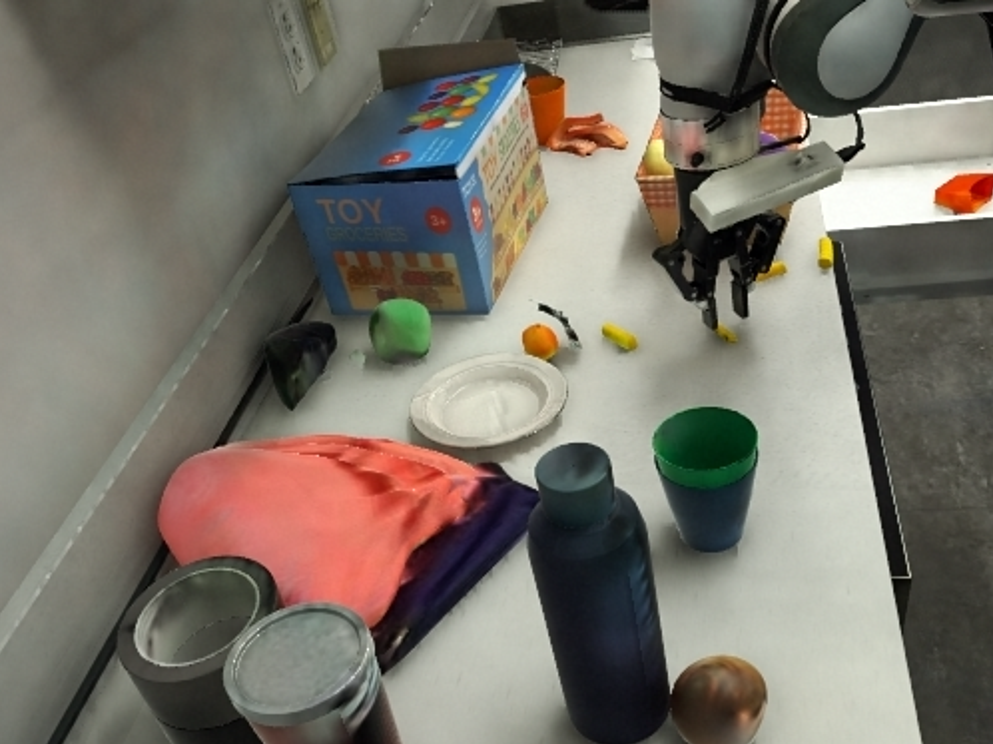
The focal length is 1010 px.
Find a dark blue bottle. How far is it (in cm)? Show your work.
Pixel: (579, 589)
Edge pixels: (548, 631), (657, 609)
Size in the image = sqrt((657 - 548)**2 + (631 - 609)**2) = 111 px
Real size ~ 6.9 cm
Depth = focal length * real size / size in the image = 1010 * 6.9 / 111 = 62.8 cm
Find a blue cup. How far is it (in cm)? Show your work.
Pixel: (698, 511)
Edge pixels: (668, 503), (751, 498)
Size in the image = sqrt((751 - 668)**2 + (503 - 498)**2) = 83 px
Real size ~ 6.3 cm
Depth = focal length * real size / size in the image = 1010 * 6.3 / 83 = 76.7 cm
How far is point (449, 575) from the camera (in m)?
0.805
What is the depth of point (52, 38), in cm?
80.6
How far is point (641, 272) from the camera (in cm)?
116.9
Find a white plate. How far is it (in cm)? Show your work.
Pixel: (477, 419)
Edge pixels: (410, 420), (568, 381)
Size in the image = sqrt((568 - 410)**2 + (420 - 381)**2) = 163 px
Real size ~ 15.7 cm
Depth = focal length * real size / size in the image = 1010 * 15.7 / 163 = 97.3 cm
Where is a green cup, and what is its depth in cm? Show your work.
Pixel: (722, 451)
Edge pixels: (654, 447), (755, 447)
Size in the image = 755 - 654 = 101 px
Real size ~ 7.7 cm
Depth = focal length * real size / size in the image = 1010 * 7.7 / 101 = 77.0 cm
